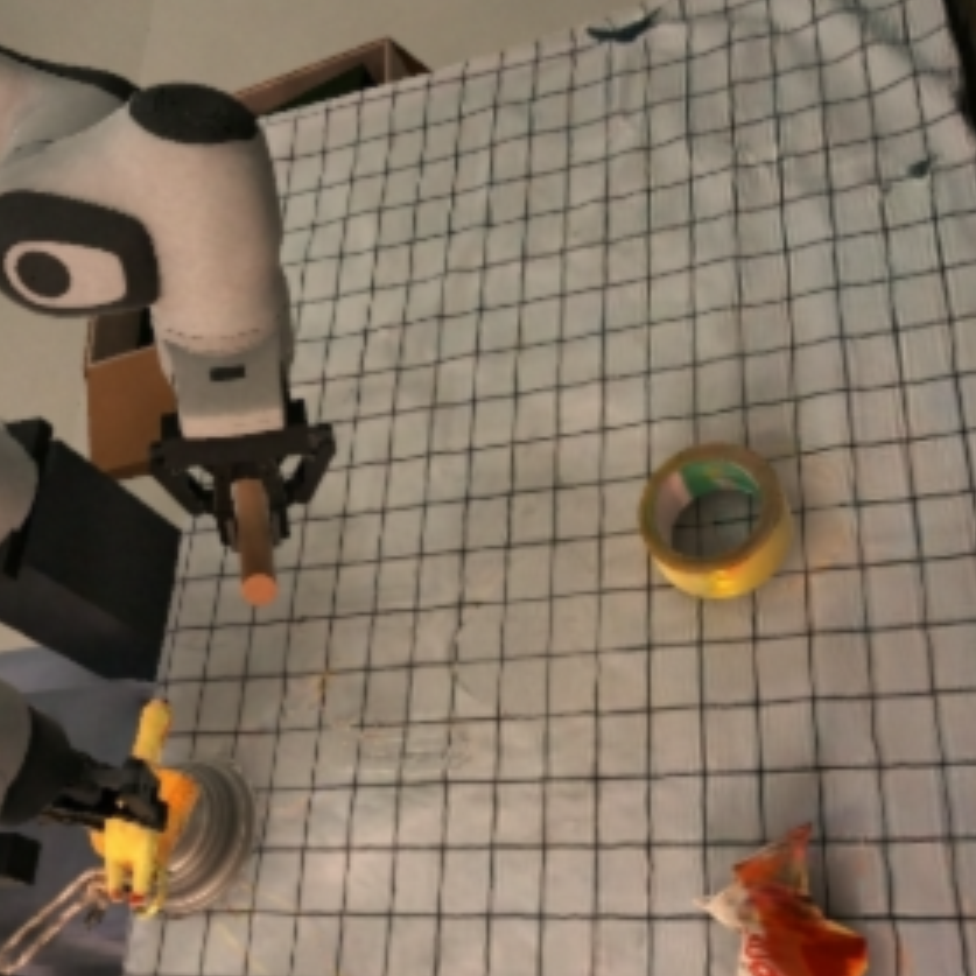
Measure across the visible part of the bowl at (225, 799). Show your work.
Real span ≈ 11.4 cm
Edges: (206, 909), (213, 759)
Span in pixels = √((213 − 206)² + (909 − 759)²) = 150 px
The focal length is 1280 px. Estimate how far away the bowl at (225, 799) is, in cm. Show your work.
Depth = focal length × real span / span in pixels = 1280 × 11.4 / 150 = 97.3 cm
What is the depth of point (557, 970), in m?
0.856
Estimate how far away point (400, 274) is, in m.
1.195
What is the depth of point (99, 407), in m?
1.629
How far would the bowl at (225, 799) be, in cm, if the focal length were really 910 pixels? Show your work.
Depth = focal length × real span / span in pixels = 910 × 11.4 / 150 = 69.2 cm
